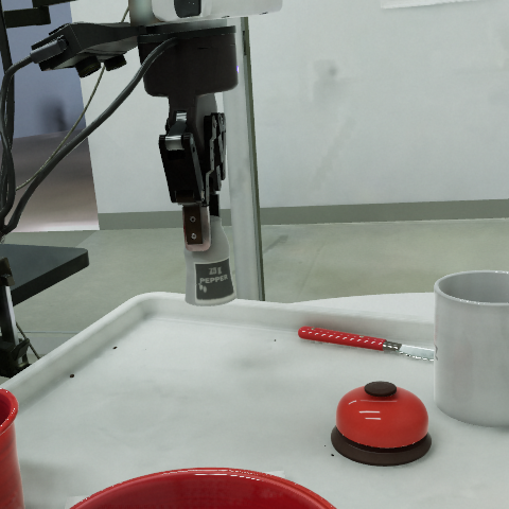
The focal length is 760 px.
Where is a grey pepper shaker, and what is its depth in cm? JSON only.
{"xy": [213, 283], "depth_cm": 63.2}
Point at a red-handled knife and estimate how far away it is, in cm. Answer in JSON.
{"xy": [381, 343], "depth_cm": 70.1}
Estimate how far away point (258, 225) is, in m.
2.39
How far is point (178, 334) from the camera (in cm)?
79.0
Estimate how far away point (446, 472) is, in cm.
51.0
